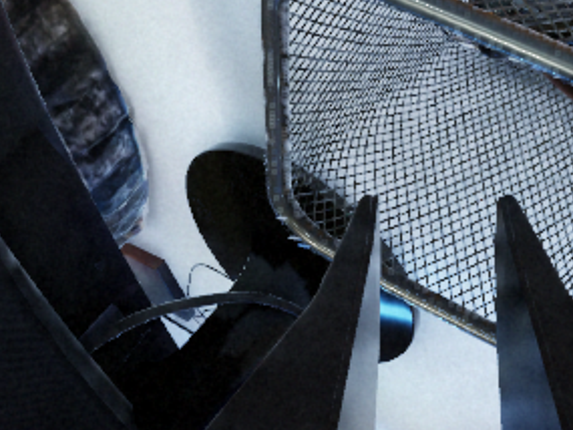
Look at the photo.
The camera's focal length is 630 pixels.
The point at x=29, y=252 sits 0.289 metres from the camera.
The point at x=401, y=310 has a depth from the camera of 0.396 metres.
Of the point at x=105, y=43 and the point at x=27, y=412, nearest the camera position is the point at x=27, y=412.
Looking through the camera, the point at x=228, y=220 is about 0.446 metres away.
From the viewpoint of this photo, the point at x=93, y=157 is 0.450 metres away.
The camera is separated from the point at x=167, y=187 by 0.517 metres.
